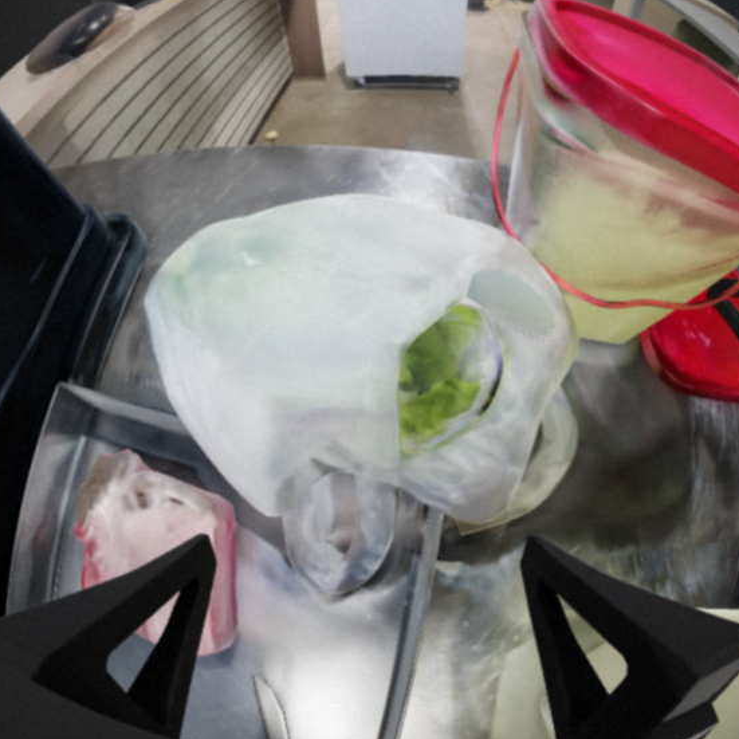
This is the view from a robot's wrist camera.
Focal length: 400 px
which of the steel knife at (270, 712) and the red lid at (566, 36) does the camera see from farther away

The steel knife

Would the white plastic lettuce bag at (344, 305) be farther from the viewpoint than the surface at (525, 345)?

No

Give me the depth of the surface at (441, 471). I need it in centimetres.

21.0 centimetres

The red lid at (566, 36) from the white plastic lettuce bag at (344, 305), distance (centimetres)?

16.4 centimetres

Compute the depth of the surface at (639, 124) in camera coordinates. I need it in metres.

0.105 metres

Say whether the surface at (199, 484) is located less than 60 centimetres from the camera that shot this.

Yes

